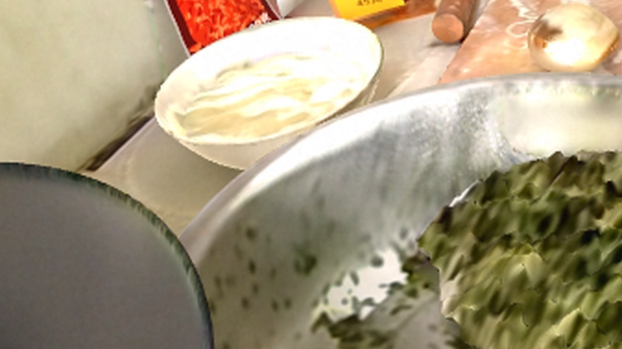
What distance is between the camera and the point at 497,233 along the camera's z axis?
48.6cm

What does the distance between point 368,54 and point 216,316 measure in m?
0.306

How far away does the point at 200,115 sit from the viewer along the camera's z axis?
68.4 cm

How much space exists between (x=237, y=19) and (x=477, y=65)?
0.819ft

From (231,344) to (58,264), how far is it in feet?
0.313

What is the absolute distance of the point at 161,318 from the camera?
0.350m

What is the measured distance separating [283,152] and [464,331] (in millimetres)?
147

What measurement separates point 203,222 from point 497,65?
0.977 ft

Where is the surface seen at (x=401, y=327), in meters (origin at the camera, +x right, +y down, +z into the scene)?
(0.051, 0.087, 0.476)

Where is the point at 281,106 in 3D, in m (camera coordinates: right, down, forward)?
(-0.022, -0.052, 0.658)

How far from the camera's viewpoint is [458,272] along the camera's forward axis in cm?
48.4

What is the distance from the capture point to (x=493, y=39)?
0.682 metres

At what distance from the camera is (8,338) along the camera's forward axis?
42.0 centimetres

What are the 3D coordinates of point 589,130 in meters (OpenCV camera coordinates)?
(0.169, -0.027, 0.499)

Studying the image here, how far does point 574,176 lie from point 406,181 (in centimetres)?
10.5

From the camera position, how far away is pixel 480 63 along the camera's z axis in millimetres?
657

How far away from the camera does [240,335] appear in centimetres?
45.3

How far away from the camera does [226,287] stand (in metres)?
0.458
